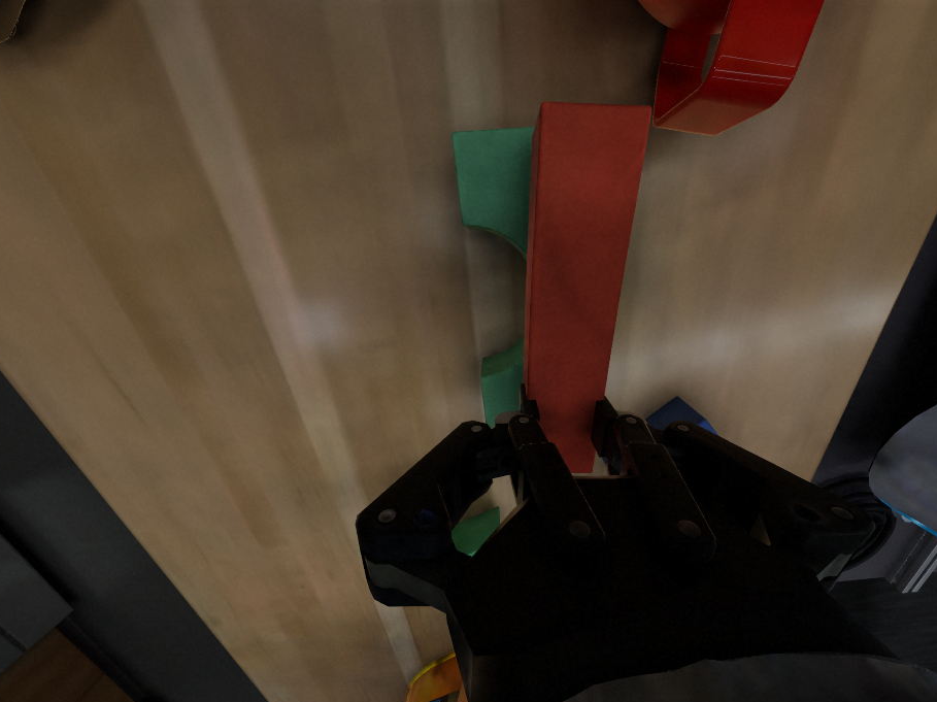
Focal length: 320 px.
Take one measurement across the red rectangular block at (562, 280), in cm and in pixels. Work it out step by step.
Actual size ≈ 3.9 cm
Opposite edges: (526, 275), (620, 290)
Apparent size = √((620 - 526)² + (290 - 275)²) = 95 px
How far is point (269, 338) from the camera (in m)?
0.20
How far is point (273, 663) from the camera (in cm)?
36.6
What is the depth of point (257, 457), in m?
0.24
